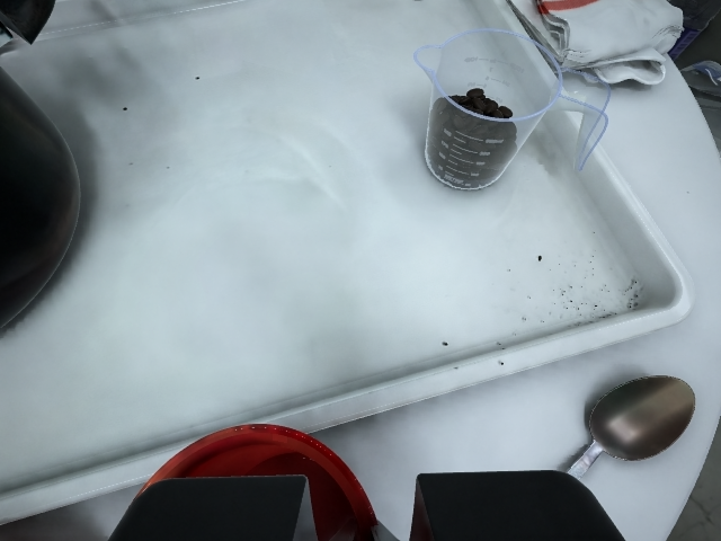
Query: Going by depth from the camera, is the spoon @ (633, 433) the nearer one relative to the jug @ (526, 77)?
Result: Yes
Query: depth of the white cloth @ (640, 69)
[centimetres] No need to be exact. Don't use digits.
Result: Thirty-six centimetres
Query: Estimate, in the real 3D scene, the distance from point (522, 195) to the white cloth @ (640, 69). [centimetres] No need to be exact. Don't use digits.
Result: Nineteen centimetres
Query: which is deeper point (430, 416) or point (675, 206)
Result: Point (675, 206)
Query: Depth-wise, which is further back, point (149, 196) or point (569, 378)?
Result: Point (149, 196)
Query: How far into the scene is point (395, 122), counting from the camera? [centimetres] No need to be exact. Don't use digits.
Result: Thirty-four centimetres
Query: Quick check: how far is the spoon @ (633, 433) from the jug @ (526, 77)? [centimetres] No need to be exact. Don't use digits.
Result: Twenty-five centimetres
Query: How far does the camera sit from point (521, 186)? [centimetres] No need to be exact. Don't use digits.
Result: Thirty-one centimetres
